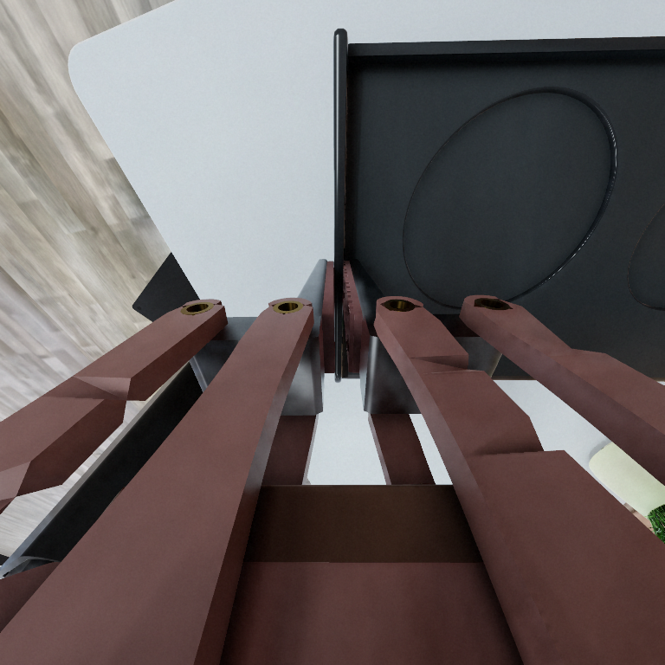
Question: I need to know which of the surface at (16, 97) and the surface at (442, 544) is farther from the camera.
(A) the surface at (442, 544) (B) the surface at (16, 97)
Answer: B

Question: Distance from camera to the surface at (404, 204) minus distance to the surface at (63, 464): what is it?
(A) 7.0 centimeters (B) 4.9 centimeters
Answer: A

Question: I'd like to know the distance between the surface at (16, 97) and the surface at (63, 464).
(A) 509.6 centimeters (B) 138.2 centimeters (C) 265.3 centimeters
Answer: B

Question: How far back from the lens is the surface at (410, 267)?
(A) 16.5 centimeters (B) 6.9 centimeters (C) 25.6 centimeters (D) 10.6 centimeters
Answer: D

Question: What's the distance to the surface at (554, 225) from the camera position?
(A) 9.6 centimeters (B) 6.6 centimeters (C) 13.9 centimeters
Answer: A

